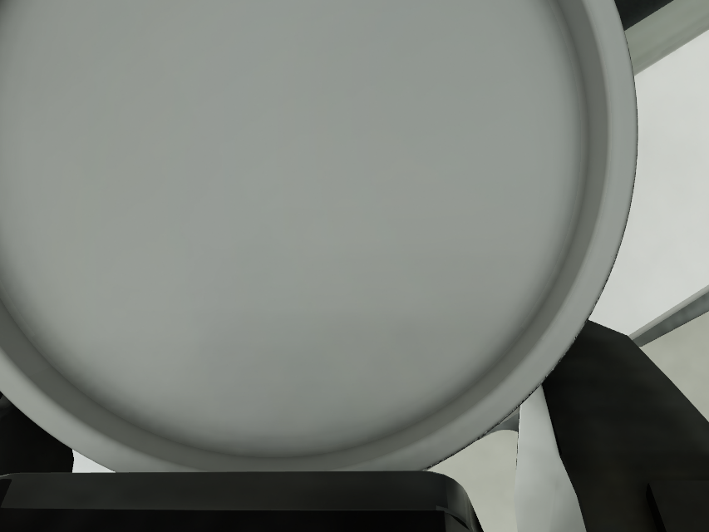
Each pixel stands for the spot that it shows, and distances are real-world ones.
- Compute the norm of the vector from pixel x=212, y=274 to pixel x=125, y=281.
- approximately 0.8 centimetres
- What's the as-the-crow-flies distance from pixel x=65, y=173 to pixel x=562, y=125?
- approximately 4.7 centimetres
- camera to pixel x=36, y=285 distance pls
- approximately 10.6 centimetres
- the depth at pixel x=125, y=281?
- approximately 10.5 centimetres
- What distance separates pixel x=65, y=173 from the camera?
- approximately 10.5 centimetres
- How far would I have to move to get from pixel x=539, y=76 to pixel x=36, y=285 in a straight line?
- approximately 5.1 centimetres
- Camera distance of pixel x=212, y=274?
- approximately 10.5 centimetres
